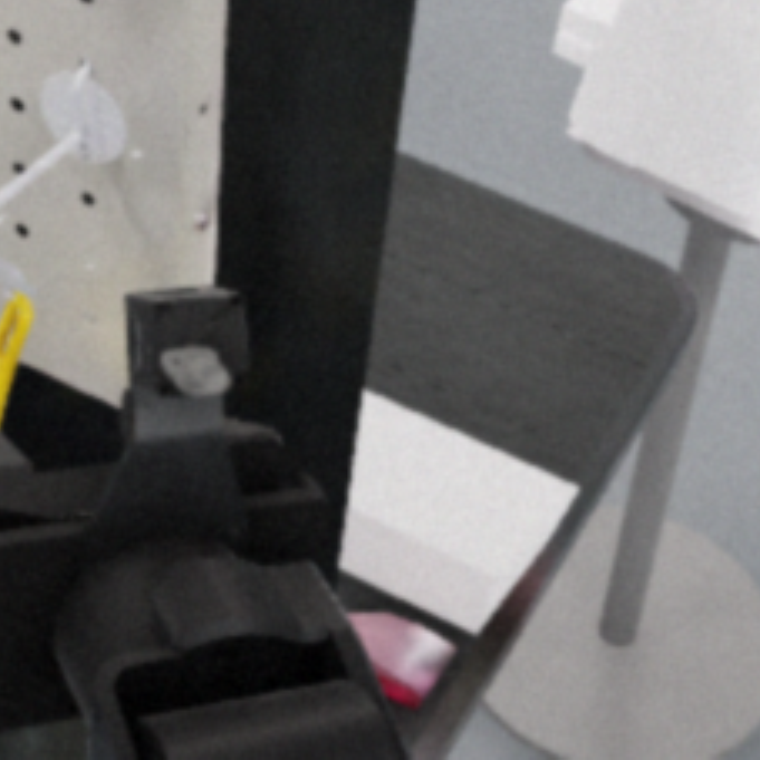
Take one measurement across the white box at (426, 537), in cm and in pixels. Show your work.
Physical size ≈ 8.9 cm
Endpoints: (399, 598), (472, 438)
Size in the image = √((472 - 399)² + (598 - 438)²) = 176 px
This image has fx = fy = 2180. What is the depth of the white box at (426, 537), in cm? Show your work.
Depth = focal length · physical size / size in the image = 2180 · 8.9 / 176 = 110.2 cm
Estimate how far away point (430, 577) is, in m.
1.074
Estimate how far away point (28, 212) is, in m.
0.779
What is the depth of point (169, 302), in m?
0.557
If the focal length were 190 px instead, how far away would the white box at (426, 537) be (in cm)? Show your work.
Depth = focal length · physical size / size in the image = 190 · 8.9 / 176 = 9.6 cm
